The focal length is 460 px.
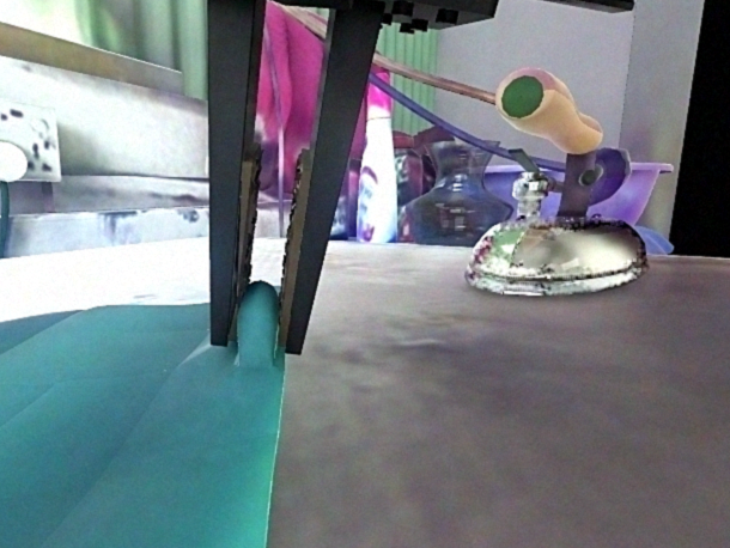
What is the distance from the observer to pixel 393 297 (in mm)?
281

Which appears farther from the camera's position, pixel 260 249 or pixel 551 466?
pixel 260 249

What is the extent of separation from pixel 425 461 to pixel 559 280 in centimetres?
21.4

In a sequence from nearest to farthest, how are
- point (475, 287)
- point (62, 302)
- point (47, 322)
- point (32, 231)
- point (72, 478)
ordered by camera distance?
point (72, 478), point (47, 322), point (62, 302), point (475, 287), point (32, 231)

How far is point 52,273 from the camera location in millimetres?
337

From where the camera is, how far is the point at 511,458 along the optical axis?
0.112 metres

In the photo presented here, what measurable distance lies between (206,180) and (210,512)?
0.729m

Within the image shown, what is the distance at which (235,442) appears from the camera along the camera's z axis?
0.079 m

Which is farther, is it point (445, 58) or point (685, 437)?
point (445, 58)

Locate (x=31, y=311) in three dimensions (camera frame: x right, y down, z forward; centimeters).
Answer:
(-18.0, 2.1, 22.5)

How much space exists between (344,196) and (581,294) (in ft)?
1.923

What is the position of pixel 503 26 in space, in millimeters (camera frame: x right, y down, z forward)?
(485, -902, 1779)

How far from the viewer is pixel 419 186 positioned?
0.843 m

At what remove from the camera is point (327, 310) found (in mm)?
245

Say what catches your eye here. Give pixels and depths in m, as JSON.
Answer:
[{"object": "silver iron", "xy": [578, 262], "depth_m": 0.302}, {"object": "white bottle", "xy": [371, 200], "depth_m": 0.728}]

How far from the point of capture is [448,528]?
0.287 feet

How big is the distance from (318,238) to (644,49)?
1.868 meters

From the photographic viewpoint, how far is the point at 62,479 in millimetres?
79
